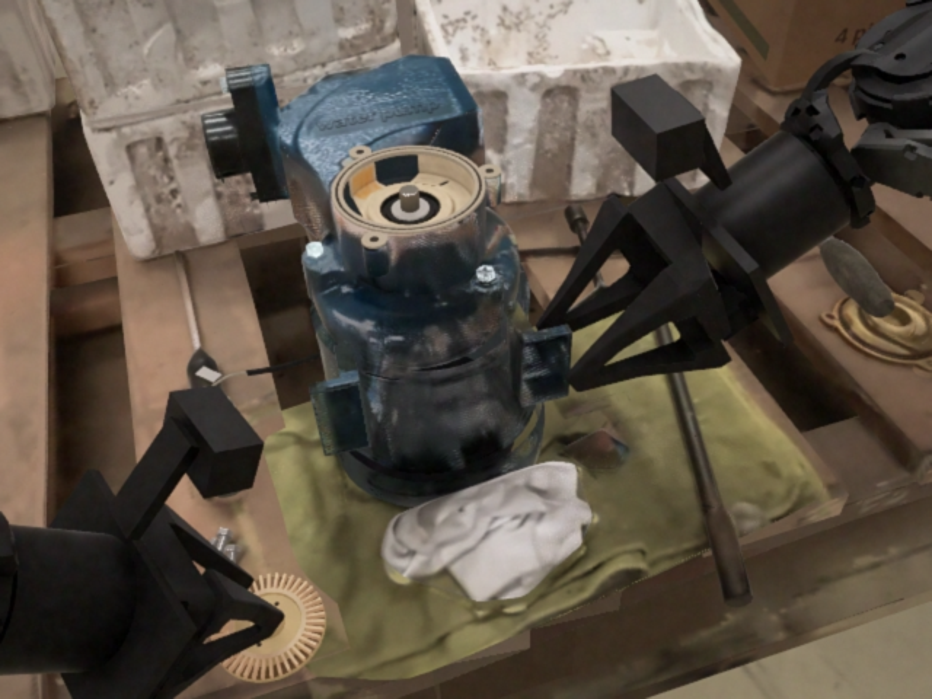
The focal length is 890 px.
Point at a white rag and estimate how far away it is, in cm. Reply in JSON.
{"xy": [523, 546], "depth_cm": 47.4}
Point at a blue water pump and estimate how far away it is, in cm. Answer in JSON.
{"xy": [389, 412], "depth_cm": 46.6}
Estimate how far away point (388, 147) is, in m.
0.476
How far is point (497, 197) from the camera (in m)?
0.456
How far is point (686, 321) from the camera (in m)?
0.428
